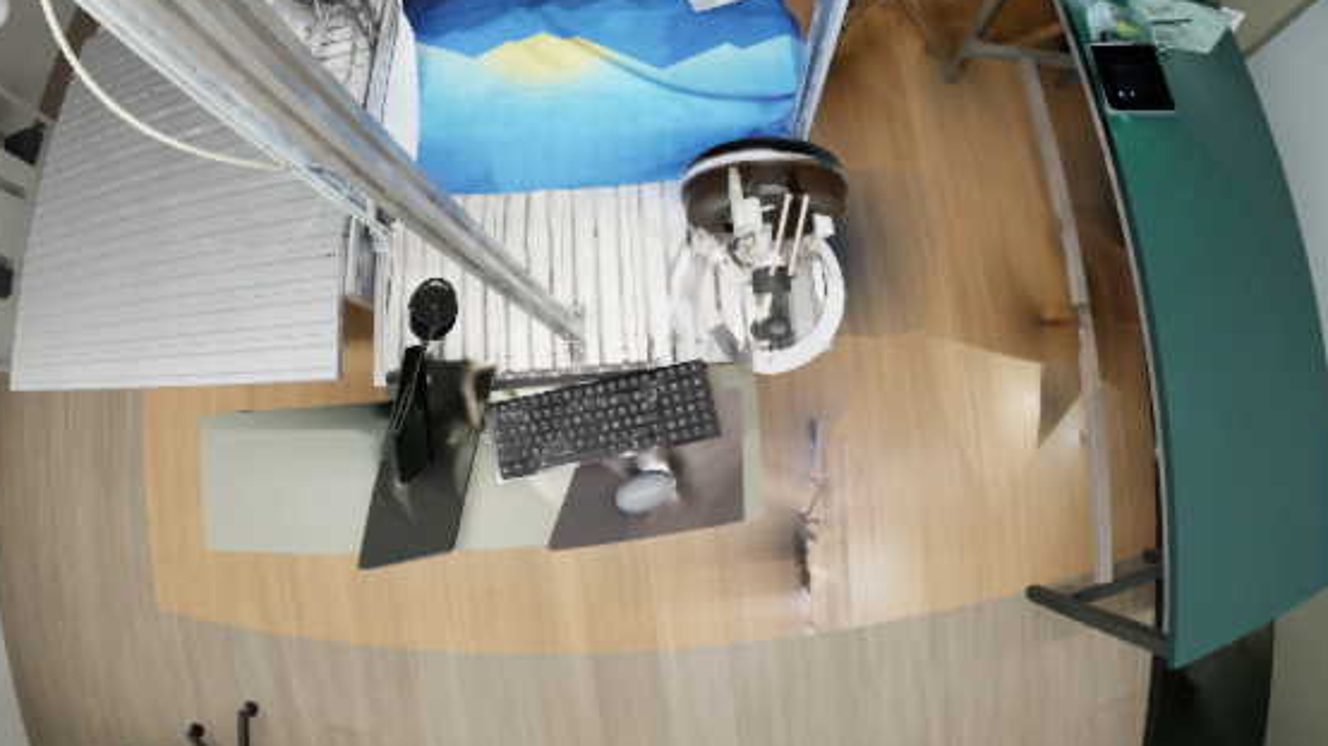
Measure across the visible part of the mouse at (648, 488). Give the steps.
Real size ≈ 9.8 cm
Edges: (618, 504), (673, 476)
Size in the image = √((673 - 618)² + (504 - 476)²) = 62 px
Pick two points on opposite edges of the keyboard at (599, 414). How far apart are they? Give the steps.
Real size ≈ 13.1 cm
Edges: (593, 381), (609, 460)
Size in the image = √((609 - 593)² + (460 - 381)²) = 81 px
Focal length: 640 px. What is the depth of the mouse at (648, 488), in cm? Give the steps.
Depth = focal length · real size / size in the image = 640 · 9.8 / 62 = 101.2 cm
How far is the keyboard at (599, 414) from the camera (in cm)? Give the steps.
Depth = focal length · real size / size in the image = 640 · 13.1 / 81 = 103.5 cm
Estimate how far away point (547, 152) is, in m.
1.107
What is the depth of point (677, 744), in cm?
150.4
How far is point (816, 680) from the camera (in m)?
1.569
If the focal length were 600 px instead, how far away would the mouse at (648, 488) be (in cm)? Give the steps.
Depth = focal length · real size / size in the image = 600 · 9.8 / 62 = 94.8 cm
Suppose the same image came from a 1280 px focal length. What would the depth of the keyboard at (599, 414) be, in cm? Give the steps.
Depth = focal length · real size / size in the image = 1280 · 13.1 / 81 = 207.0 cm
